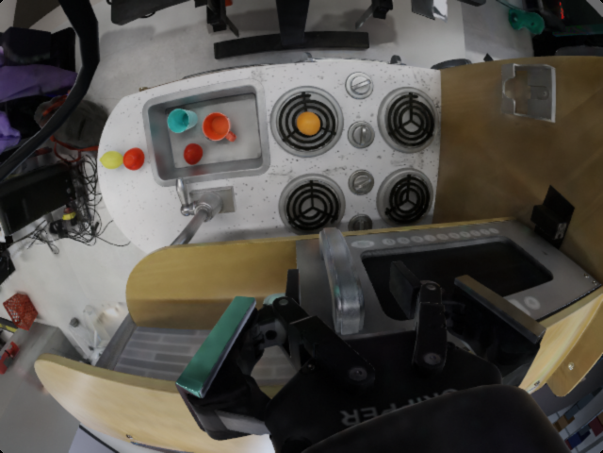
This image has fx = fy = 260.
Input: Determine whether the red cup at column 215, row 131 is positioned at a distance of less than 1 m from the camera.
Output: yes
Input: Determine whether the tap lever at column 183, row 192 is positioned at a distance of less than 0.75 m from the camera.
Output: yes
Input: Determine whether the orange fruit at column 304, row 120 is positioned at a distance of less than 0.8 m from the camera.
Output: yes
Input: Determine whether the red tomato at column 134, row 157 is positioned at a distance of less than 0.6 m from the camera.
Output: yes
